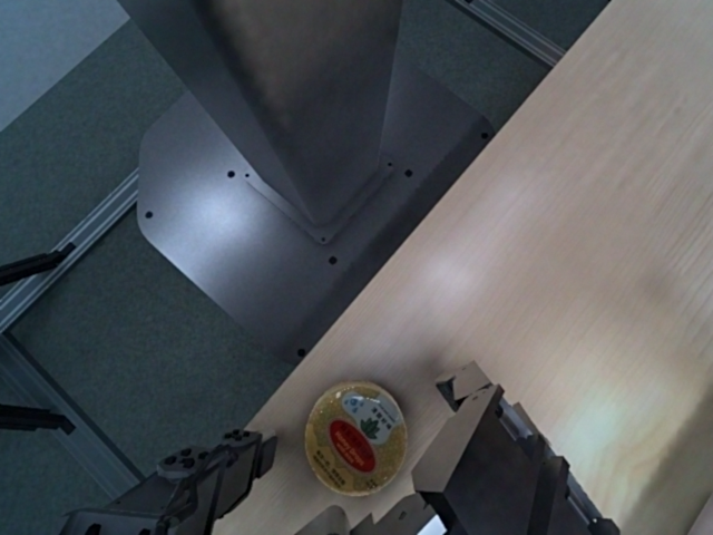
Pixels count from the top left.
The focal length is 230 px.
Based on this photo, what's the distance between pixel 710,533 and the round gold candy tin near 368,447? My estimate is 24.4 cm.
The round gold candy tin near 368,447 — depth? 15.9 cm, roughly.
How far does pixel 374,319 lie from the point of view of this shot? Roughly 19.0 cm from the viewpoint.
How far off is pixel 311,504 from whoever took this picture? Estimated at 17.3 cm.
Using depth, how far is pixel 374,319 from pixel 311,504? Close to 14.4 cm.
